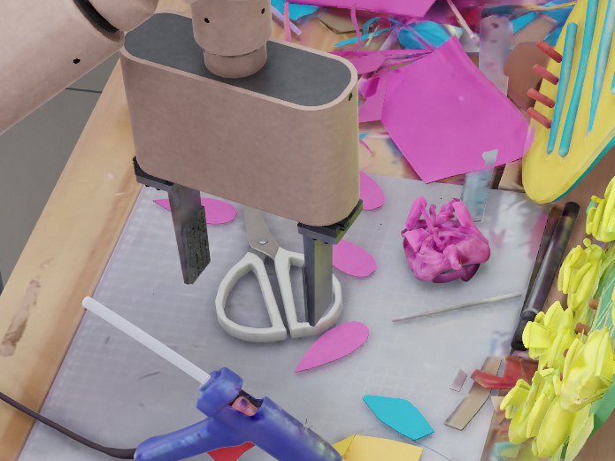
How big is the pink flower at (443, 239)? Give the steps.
Actual size ≈ 6.0 cm
Edges: (403, 239), (487, 239)
Size in the image = 487 - 403 = 84 px
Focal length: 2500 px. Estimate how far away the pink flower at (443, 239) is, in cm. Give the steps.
Distance from the camera = focal length × actual size / size in the image = 2500 × 6.0 / 84 = 178.6 cm
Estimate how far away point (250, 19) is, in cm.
143.7
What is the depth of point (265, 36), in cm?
145.4
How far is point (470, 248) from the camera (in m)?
1.724
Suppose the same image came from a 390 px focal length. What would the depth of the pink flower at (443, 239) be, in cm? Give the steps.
Distance from the camera = focal length × actual size / size in the image = 390 × 6.0 / 84 = 27.9 cm
